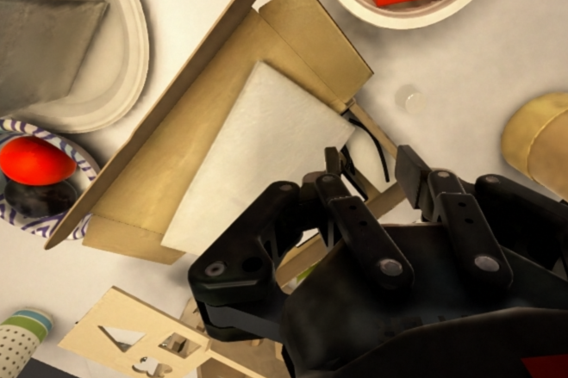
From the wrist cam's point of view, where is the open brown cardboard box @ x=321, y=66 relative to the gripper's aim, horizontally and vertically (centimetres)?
2.2 left; 4.0 up
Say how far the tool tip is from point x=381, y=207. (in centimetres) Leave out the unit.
18.9
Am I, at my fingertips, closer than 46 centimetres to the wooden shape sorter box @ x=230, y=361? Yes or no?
Yes.
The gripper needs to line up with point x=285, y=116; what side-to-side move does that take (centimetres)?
5.4 left
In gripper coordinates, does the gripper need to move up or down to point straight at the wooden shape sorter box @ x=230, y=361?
down
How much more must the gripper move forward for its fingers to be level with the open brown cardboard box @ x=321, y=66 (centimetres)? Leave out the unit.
10.0
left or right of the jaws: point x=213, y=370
left
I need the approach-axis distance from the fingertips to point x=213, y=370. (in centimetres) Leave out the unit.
7.5
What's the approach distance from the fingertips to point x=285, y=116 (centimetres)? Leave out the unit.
9.3
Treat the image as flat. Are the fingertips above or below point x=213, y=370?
Above.
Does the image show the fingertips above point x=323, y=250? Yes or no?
Yes.
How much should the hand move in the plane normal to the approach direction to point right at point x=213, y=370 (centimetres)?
17.7 left; 36.9 down
